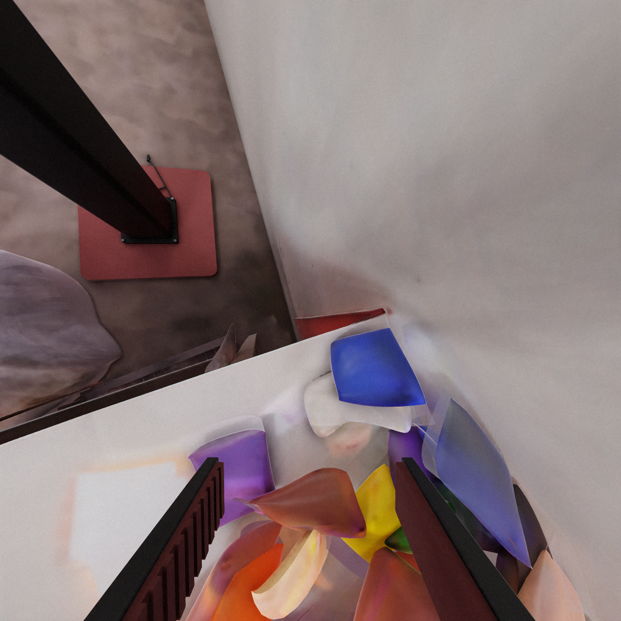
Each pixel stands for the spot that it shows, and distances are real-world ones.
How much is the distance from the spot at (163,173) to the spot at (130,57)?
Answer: 21.4 inches
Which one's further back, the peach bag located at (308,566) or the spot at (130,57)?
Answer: the spot at (130,57)
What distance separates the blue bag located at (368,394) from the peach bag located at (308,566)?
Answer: 3.9 inches
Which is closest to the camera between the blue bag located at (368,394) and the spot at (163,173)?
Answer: the blue bag located at (368,394)
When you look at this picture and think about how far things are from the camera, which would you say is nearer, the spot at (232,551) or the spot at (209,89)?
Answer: the spot at (232,551)
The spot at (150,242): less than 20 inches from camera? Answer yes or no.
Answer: no
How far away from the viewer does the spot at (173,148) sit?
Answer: 33.4 inches
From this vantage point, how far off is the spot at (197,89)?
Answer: 35.1 inches
